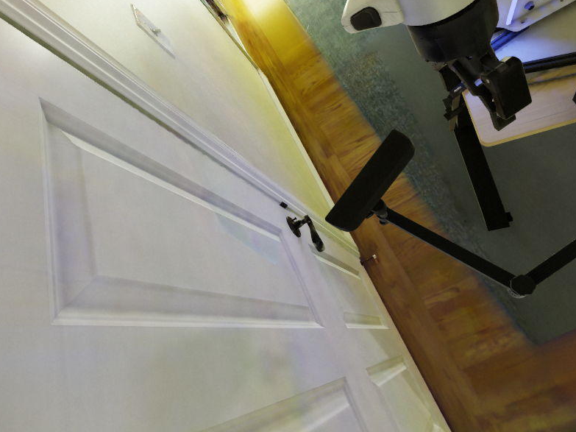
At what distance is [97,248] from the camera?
0.33m

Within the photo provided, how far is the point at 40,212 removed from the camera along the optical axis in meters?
0.29

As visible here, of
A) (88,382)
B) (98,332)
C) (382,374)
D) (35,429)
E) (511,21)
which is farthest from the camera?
(382,374)

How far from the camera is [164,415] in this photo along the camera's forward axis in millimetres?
305

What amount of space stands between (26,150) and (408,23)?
36.7 cm

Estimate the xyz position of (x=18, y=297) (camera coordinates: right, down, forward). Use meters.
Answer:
(-0.190, 0.057, 0.241)

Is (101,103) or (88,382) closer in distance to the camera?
(88,382)

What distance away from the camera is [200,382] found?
364 mm

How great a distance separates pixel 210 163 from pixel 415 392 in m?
1.06

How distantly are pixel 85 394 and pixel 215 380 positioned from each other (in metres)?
0.16

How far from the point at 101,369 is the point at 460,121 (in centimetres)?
170.3

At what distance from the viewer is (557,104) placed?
814 millimetres

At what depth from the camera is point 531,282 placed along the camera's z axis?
1.719 feet

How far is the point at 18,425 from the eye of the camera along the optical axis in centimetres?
20.7

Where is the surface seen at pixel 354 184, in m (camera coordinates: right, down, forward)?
(0.099, -0.049, 0.554)

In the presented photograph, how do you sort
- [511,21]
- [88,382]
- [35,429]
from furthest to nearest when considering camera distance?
[511,21]
[88,382]
[35,429]

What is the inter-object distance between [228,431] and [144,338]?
0.14 meters

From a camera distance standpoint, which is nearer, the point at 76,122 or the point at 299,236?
the point at 76,122

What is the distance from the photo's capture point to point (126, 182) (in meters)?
0.42

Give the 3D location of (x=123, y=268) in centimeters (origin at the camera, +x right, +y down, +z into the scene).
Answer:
(-16.4, 5.1, 34.8)

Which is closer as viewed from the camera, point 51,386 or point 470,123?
point 51,386

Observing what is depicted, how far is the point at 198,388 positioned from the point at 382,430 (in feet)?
1.88

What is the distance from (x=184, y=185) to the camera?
0.57 m
